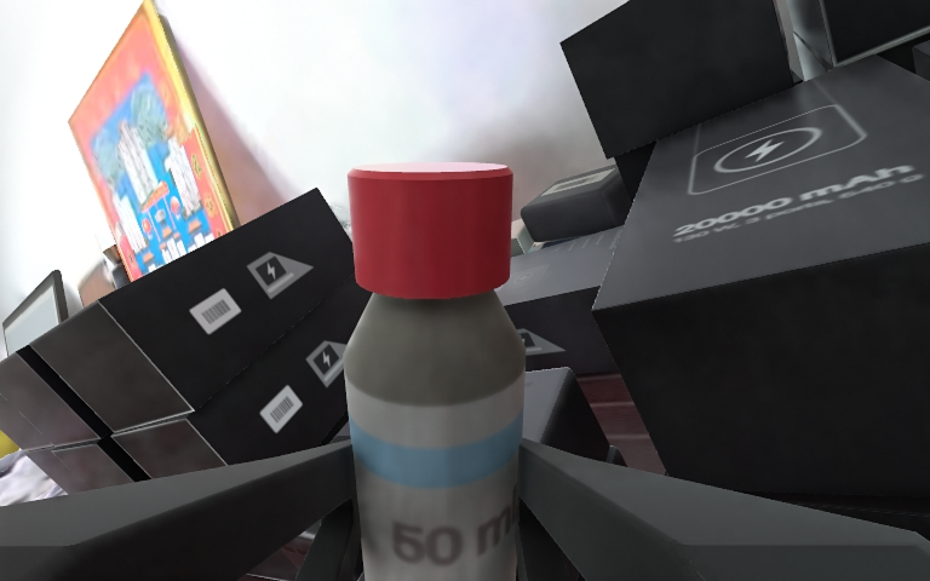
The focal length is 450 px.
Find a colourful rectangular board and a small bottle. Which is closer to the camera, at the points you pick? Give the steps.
Colourful rectangular board: pixel (167, 176), depth ~ 71.2 cm
Small bottle: pixel (454, 508), depth ~ 7.9 cm
Compare the depths: 7.9 < 71.2
Closer: small bottle
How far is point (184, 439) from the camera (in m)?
0.260
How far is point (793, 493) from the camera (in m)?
0.134
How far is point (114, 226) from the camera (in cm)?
85.4
